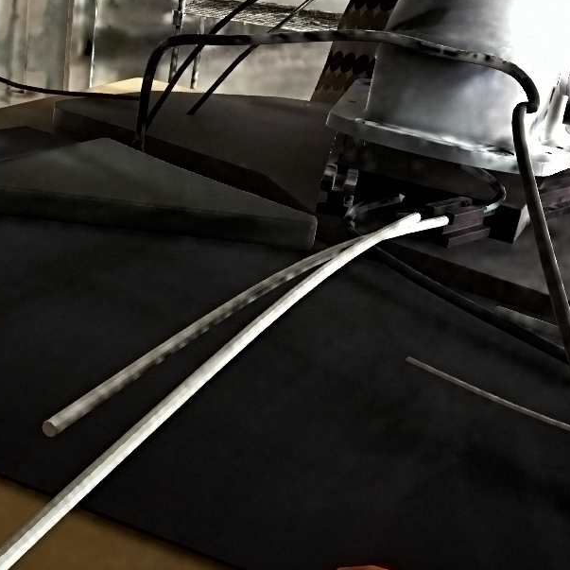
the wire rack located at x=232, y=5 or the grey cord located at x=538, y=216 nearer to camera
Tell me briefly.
Going with the grey cord.

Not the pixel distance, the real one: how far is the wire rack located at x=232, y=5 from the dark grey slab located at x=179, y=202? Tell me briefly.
210.8 cm or so.

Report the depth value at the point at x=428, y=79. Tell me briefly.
The point at x=428, y=79 sits about 65.6 cm away.

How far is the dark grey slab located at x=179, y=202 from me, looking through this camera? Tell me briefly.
It's about 59.7 cm away.

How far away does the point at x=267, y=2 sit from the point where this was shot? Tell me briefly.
That's 274.5 cm.

